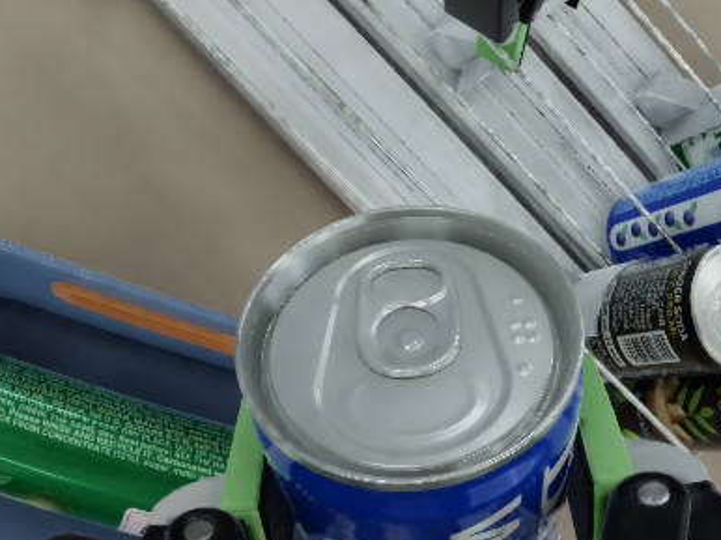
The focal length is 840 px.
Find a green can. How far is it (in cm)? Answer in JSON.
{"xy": [88, 428], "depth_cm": 26.6}
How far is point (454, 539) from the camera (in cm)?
11.1
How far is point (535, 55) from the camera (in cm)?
44.8
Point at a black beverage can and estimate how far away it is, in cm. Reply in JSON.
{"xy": [675, 320], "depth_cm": 30.8}
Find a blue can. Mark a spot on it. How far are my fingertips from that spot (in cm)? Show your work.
Where the fingertips would meet: pixel (422, 399), depth ≈ 16.0 cm
Blue can: pixel (473, 352), depth ≈ 11.9 cm
Forward = object depth - fingertip depth = 11.9 - 16.0 = -4.1 cm
Right of the fingertips ≈ 0.8 cm
Down from the fingertips ≈ -2.0 cm
Distance = sqrt(forward^2 + right^2 + down^2) = sqrt((-4.1)^2 + 0.8^2 + (-2.0)^2) = 4.6 cm
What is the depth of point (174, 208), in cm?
35.5
